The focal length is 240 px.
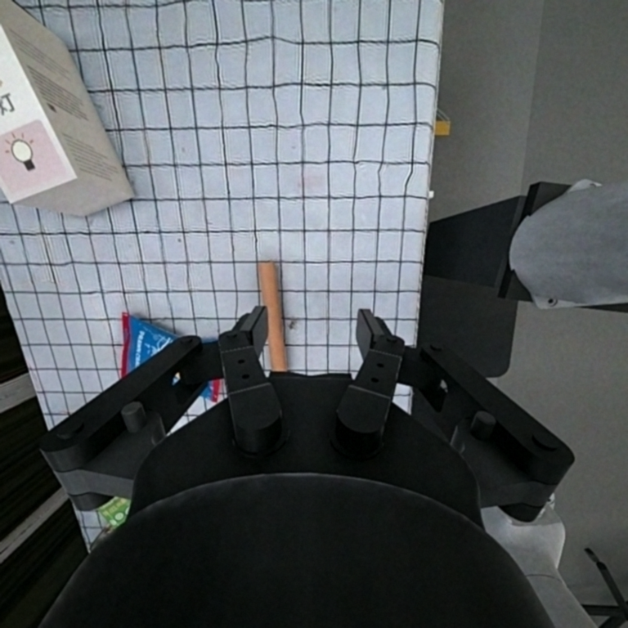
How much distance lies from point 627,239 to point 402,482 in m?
0.367

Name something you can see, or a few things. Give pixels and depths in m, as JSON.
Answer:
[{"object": "wooden stick", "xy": [272, 291], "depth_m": 0.378}]

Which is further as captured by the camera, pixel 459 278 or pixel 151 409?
pixel 459 278

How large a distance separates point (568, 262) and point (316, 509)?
0.426 m

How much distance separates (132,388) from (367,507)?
0.083 metres

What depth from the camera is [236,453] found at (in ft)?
0.197

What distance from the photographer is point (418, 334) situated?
94.2 centimetres

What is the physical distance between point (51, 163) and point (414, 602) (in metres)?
0.451

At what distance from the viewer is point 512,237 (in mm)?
379

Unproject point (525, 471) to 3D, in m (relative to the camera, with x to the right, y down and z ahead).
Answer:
(0.055, 0.041, 0.064)

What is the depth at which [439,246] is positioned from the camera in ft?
1.944

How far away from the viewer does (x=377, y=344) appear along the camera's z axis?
10.9 cm

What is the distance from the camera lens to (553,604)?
0.309m

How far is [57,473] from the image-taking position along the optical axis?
2.42 inches

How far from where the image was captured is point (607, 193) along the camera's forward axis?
0.289 m

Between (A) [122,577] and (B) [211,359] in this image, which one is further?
(B) [211,359]

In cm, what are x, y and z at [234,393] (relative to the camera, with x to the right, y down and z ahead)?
(-2.2, 2.2, 6.8)

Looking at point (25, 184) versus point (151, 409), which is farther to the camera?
point (25, 184)
